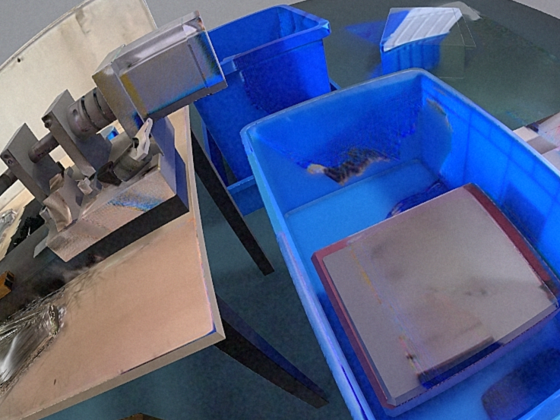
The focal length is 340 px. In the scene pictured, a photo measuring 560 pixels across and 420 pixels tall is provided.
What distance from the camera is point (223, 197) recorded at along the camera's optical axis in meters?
0.867

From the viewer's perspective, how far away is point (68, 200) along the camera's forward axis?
0.309m

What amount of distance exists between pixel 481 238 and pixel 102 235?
53.2 cm

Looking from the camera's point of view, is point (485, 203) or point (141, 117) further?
point (485, 203)

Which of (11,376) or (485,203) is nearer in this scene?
(11,376)

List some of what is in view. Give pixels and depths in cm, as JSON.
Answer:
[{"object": "metal machine", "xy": [131, 199], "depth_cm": 32.1}]

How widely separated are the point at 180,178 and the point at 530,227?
0.559 metres

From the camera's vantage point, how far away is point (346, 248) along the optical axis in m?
0.537

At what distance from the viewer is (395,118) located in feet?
2.406

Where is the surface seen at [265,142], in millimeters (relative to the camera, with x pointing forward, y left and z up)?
(694, 33, 140)

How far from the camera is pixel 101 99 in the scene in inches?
11.84

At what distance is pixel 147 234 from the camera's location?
0.386 metres

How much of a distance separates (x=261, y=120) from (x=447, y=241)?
1.375 feet

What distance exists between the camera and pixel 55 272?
14.64 inches

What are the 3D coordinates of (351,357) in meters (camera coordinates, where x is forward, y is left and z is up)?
(0.556, -0.123, -0.267)

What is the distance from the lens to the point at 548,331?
1.453 ft

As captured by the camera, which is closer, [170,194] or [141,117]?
[141,117]

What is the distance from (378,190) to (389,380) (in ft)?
1.704
